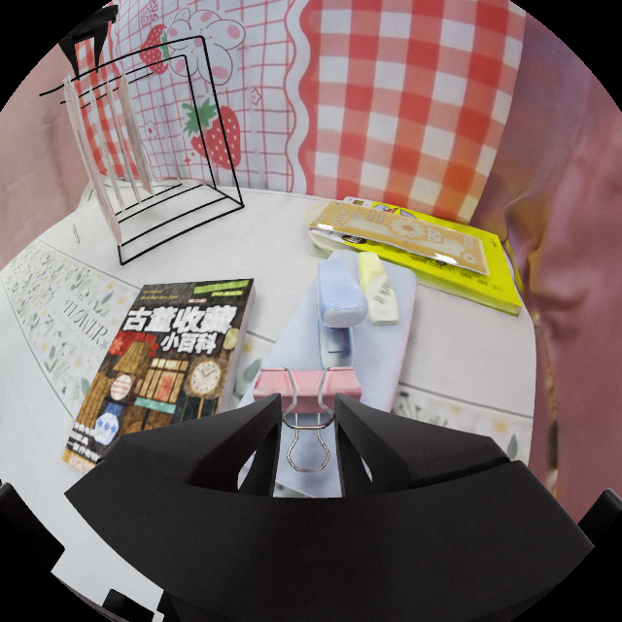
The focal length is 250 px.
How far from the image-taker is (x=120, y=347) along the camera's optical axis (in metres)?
0.188

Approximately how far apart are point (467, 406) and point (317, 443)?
0.410 feet

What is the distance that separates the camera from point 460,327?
0.215m

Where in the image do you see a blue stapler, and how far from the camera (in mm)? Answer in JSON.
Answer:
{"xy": [340, 299], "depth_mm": 124}

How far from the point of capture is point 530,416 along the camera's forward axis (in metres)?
0.148

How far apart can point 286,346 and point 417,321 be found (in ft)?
0.416

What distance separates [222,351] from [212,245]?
0.183 m

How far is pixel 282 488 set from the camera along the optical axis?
0.132m

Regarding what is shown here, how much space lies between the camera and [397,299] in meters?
0.195

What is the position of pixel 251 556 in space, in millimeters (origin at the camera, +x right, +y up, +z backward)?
(-6, -27, -18)

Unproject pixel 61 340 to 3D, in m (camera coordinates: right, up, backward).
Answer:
(-0.302, -0.036, -0.201)

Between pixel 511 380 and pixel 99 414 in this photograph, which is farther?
pixel 511 380

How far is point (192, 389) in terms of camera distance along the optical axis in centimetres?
15.9

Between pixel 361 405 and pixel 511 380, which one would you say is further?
pixel 511 380

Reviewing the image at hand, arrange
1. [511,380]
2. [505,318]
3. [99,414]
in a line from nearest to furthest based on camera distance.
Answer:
[99,414], [511,380], [505,318]

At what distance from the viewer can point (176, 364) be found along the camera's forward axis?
175mm

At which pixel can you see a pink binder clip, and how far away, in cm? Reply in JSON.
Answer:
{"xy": [282, 381], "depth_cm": 13.1}

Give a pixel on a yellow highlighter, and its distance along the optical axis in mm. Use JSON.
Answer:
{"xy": [385, 299], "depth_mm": 185}

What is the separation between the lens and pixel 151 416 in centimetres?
14.6

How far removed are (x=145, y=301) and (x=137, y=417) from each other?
12.5 cm
